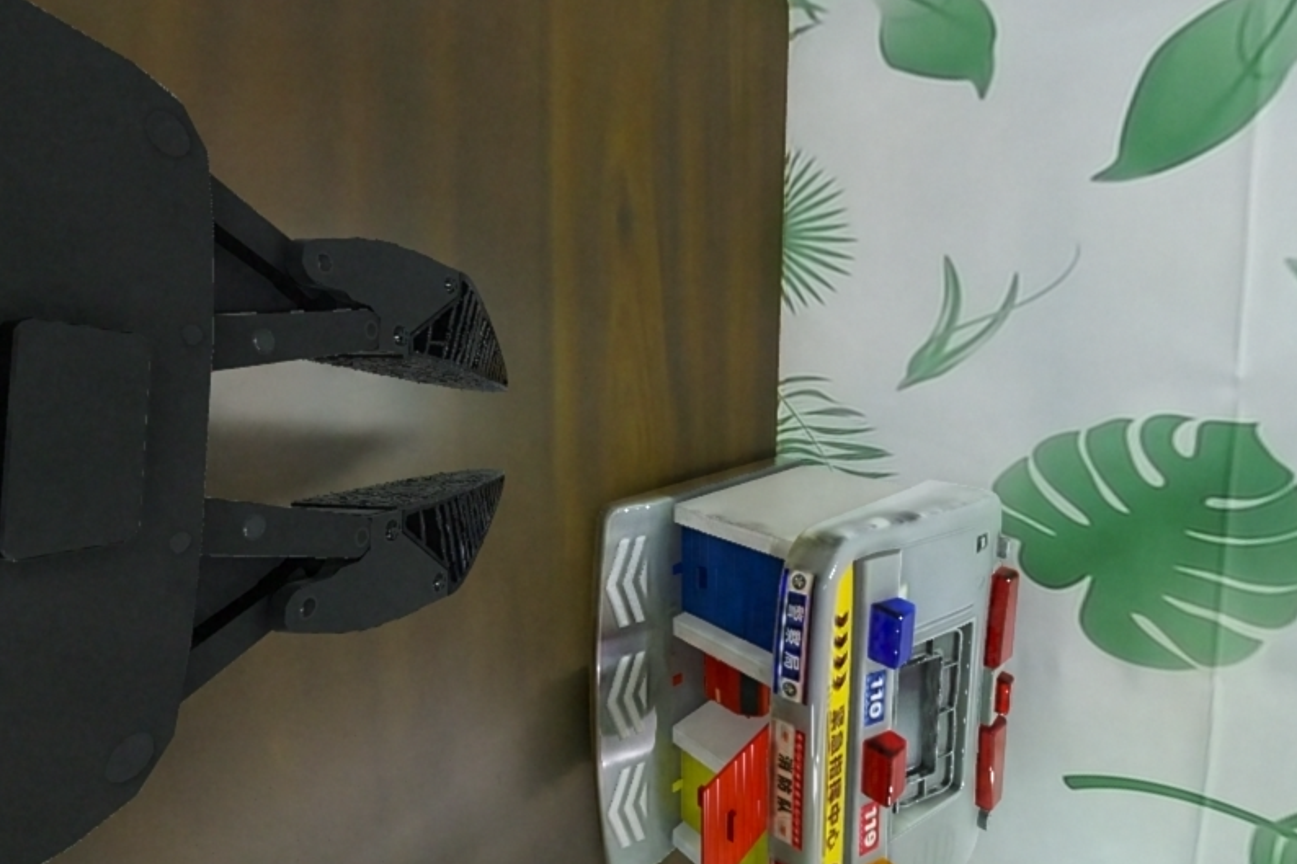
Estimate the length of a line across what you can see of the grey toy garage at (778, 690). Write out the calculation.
Actual span ≈ 24.6 cm
Edges: (589, 682), (1012, 702)
Apparent span = √((1012 − 589)² + (702 − 682)²) = 423 px
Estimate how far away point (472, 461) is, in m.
0.262
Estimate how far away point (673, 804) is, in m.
0.357
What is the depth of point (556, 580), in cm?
30.1
